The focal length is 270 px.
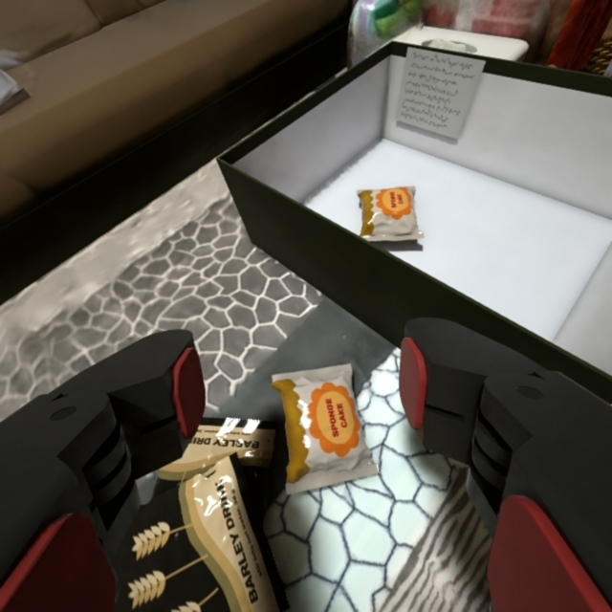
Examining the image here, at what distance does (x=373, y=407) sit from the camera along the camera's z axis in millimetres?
245

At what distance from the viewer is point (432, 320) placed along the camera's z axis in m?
0.132

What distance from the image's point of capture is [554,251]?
11.68 inches

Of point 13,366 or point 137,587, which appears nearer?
point 137,587

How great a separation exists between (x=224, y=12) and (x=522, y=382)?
125.5cm

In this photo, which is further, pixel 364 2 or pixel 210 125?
pixel 210 125

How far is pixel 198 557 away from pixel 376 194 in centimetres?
36.8

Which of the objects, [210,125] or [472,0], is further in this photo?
[210,125]

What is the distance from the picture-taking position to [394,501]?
8.27 inches

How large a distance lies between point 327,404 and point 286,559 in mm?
117

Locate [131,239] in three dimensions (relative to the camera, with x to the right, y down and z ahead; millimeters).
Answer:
(-257, -98, 396)

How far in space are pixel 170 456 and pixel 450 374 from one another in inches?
4.30

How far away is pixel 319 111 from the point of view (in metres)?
0.318

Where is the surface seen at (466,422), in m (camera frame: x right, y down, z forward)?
(0.056, 0.041, 0.094)

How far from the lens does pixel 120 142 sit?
74.2 centimetres

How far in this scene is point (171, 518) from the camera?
198mm

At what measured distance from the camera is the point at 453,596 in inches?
7.15
